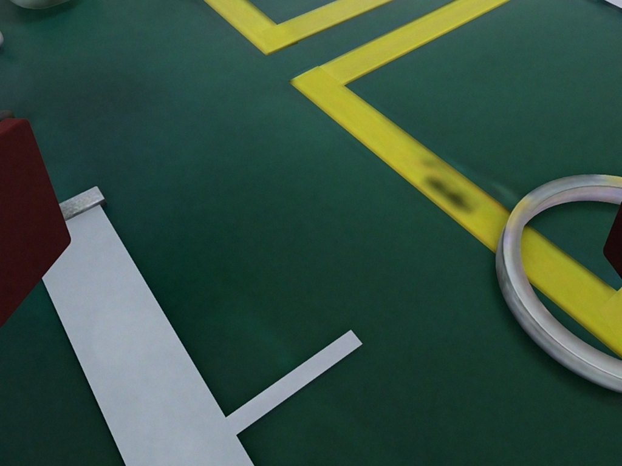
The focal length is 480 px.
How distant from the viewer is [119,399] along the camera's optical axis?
0.530 feet

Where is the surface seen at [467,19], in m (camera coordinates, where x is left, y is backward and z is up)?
(-0.094, -0.288, 0.128)

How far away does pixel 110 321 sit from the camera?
178mm

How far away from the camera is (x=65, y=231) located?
8.4cm

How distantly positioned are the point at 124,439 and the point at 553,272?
0.544 ft

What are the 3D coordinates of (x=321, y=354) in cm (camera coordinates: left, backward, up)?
(-0.4, -16.9, -4.3)

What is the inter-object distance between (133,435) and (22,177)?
111mm

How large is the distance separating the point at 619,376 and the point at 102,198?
20.7 cm

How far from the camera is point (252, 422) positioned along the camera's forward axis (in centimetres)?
15.7

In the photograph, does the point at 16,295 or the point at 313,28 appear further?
the point at 313,28

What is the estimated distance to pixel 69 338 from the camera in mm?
175

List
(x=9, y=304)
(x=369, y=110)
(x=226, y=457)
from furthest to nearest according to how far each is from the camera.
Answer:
(x=369, y=110), (x=226, y=457), (x=9, y=304)

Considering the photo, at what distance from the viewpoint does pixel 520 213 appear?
192 mm

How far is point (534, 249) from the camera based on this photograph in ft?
0.64

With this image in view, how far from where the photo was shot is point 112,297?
0.604 feet

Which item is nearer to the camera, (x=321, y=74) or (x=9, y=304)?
(x=9, y=304)

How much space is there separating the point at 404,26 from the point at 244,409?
0.23 metres
